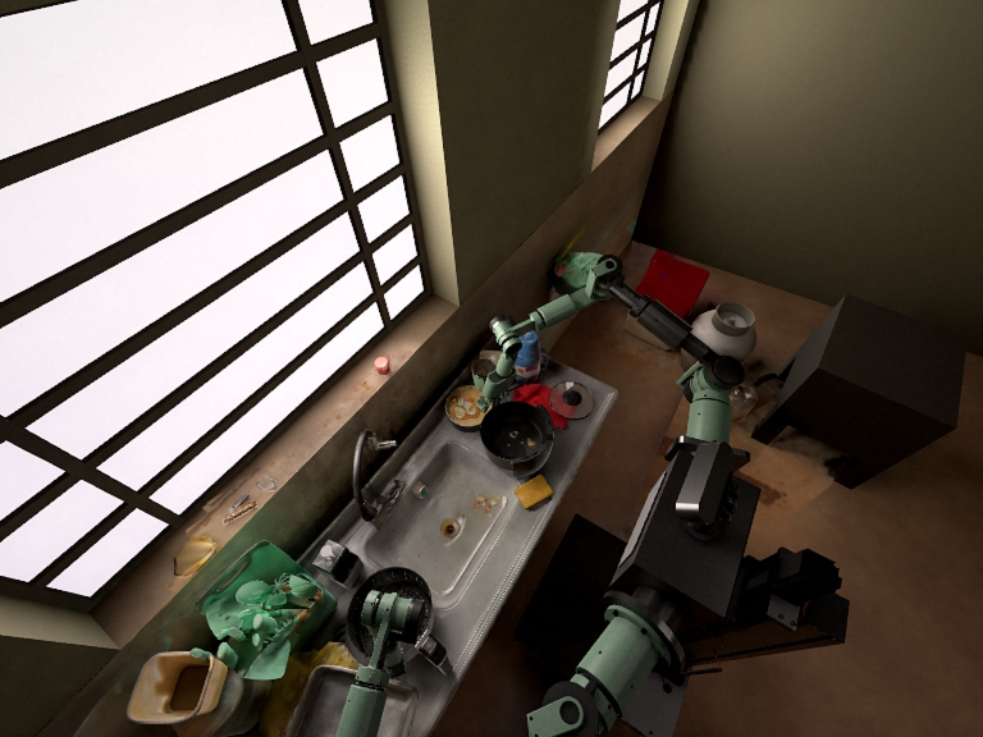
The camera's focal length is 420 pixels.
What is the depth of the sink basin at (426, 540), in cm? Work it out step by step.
Actual size ≈ 36.2 cm
Opposite edges: (403, 491), (492, 557)
Apparent size = sqrt((492 - 403)^2 + (557 - 491)^2) = 111 px
Depth = focal length * actual size / apparent size = 420 * 36.2 / 111 = 137.0 cm
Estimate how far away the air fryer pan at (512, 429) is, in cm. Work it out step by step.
Actual size ≈ 26.6 cm
Opposite edges: (517, 400), (517, 477)
Apparent size = 477 - 400 = 77 px
Depth = focal length * actual size / apparent size = 420 * 26.6 / 77 = 145.1 cm
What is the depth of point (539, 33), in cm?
119.7
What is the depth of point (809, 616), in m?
0.772
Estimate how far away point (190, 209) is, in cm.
74.5
